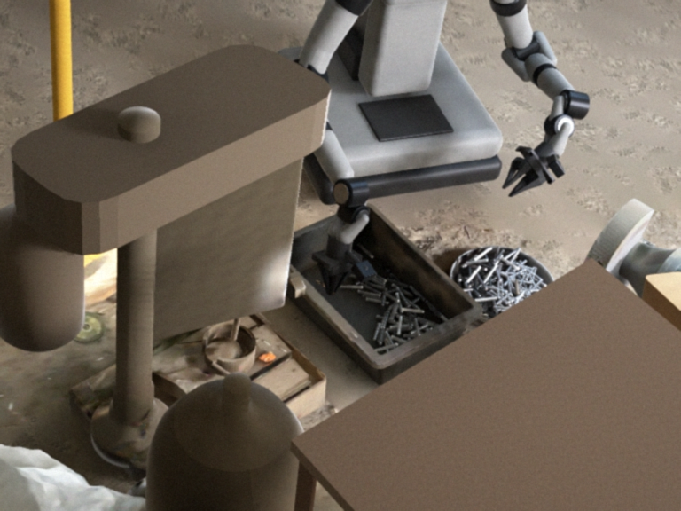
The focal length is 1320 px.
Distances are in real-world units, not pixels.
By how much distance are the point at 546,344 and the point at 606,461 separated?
22.3 cm

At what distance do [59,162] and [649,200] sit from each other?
6.223 feet

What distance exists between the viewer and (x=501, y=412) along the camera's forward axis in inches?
74.39

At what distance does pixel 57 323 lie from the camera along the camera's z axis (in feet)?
6.984

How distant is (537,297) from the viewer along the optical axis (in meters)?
2.069

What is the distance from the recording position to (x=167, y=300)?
94.81 inches

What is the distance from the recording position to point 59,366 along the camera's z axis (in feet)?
9.228

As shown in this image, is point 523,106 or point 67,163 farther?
point 523,106

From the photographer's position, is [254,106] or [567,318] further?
[254,106]

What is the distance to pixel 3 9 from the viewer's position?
3723mm

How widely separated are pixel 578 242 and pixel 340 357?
75.0cm

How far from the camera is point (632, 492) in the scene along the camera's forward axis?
5.950 feet

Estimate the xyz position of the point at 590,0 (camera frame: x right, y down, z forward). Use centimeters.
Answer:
(78.5, -80.1, 414.1)

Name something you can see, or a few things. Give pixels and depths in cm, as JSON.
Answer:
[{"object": "pedestal fan", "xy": [58, 46], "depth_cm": 259.1}]

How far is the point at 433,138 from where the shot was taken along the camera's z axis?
3.207m

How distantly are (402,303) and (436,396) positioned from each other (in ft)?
3.846

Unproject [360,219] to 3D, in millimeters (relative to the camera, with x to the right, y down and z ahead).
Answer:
(44, -79, 2907)

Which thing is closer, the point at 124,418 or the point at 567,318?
the point at 567,318
